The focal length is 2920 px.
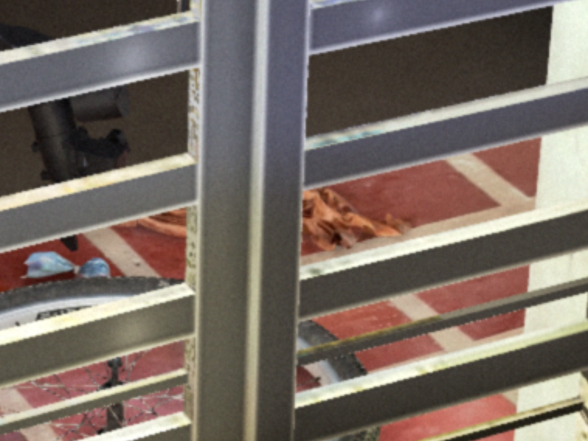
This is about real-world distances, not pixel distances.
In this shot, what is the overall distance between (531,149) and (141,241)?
0.64 m

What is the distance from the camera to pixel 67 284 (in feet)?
12.42

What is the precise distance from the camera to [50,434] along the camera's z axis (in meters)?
3.57

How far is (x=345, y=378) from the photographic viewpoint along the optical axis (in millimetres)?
3587

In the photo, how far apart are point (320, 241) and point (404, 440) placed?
0.49 m

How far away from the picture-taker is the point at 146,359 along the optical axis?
3.73 metres

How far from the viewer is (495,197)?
413.5 cm

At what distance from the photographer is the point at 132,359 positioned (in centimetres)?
372.4

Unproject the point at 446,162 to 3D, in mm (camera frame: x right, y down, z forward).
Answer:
(220, -84, 4228)

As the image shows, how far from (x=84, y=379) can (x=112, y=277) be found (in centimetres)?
18.0

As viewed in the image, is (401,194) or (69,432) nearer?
(69,432)

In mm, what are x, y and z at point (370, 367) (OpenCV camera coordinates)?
(97, 187, 3721)

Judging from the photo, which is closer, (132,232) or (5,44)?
(5,44)

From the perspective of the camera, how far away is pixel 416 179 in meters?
4.18

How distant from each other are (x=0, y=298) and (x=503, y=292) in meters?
0.67

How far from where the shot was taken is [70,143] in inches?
148.67

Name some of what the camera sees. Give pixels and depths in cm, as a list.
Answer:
- orange brown rag (325, 222): 401.0 cm

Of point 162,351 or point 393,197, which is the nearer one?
point 162,351
